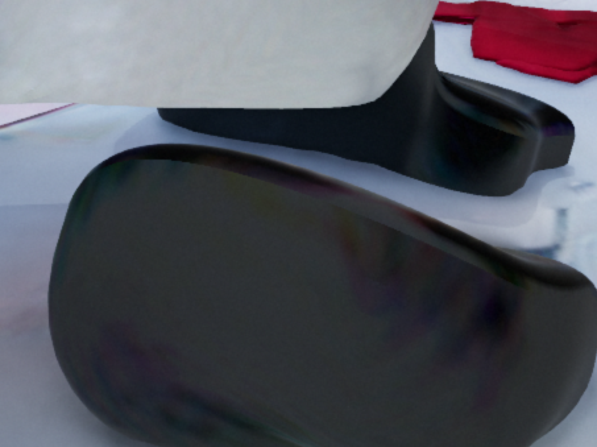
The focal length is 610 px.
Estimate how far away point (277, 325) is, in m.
0.148
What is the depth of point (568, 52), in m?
0.595
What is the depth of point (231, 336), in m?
0.152
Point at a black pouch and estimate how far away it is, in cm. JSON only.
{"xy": [398, 351], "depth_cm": 14.3}
